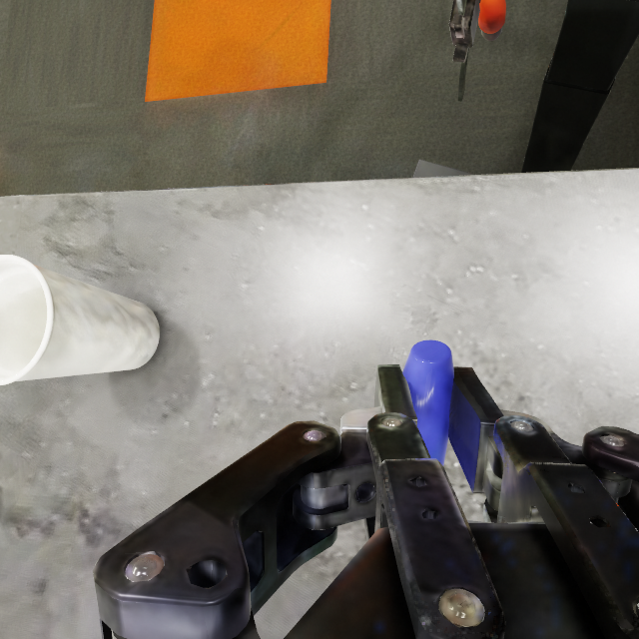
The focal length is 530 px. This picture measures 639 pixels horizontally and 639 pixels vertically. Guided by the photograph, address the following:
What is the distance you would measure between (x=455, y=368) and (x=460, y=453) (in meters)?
0.027

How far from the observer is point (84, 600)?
488 mm

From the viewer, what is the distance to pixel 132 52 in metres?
1.756

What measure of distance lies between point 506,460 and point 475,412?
2.3 cm

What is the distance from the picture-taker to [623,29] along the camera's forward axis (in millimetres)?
567

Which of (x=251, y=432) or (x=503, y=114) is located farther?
(x=503, y=114)

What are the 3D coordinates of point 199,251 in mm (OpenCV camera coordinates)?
(-112, -64, 492)

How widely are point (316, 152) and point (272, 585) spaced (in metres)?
1.521

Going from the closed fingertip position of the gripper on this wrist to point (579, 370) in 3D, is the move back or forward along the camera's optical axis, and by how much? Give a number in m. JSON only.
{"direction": "forward", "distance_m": 0.220}

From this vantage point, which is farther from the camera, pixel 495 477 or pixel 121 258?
pixel 121 258

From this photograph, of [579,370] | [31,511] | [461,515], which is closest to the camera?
[461,515]

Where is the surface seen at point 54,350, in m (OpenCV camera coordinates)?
(-0.182, 0.022, 0.363)

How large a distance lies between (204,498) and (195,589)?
22 mm

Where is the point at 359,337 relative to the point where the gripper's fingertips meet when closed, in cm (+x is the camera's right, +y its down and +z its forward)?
(0.1, -0.9, 27.0)

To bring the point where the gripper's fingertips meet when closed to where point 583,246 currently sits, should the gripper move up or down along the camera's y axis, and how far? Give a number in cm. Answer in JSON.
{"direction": "up", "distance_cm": 7.9}

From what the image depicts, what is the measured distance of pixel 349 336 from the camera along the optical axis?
1.452 ft

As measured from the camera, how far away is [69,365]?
0.391 meters

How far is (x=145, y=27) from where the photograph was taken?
175.2 centimetres

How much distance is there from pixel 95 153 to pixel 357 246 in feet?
5.241

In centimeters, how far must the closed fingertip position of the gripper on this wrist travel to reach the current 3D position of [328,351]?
27.7

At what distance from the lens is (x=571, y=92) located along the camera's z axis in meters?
0.713

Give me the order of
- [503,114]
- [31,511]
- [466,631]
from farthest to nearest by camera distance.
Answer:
[503,114]
[31,511]
[466,631]

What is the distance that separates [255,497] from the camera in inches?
3.85

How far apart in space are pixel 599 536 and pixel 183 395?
0.434 m

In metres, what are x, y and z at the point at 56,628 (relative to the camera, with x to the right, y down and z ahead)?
(-0.245, 0.288, 0.494)

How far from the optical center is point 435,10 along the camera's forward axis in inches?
57.93

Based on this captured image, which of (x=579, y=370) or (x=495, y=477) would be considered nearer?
(x=495, y=477)
